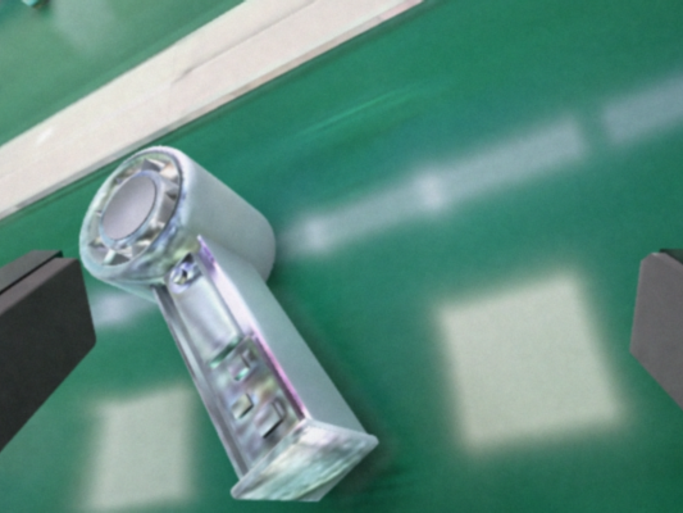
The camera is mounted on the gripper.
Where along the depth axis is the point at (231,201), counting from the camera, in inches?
8.8 inches.

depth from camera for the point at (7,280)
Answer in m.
0.066 metres.

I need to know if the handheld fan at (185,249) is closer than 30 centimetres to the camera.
Yes.

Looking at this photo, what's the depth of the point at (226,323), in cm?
17.7 centimetres.

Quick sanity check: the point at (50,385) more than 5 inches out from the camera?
No.

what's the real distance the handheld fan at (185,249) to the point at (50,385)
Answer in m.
0.137 metres.

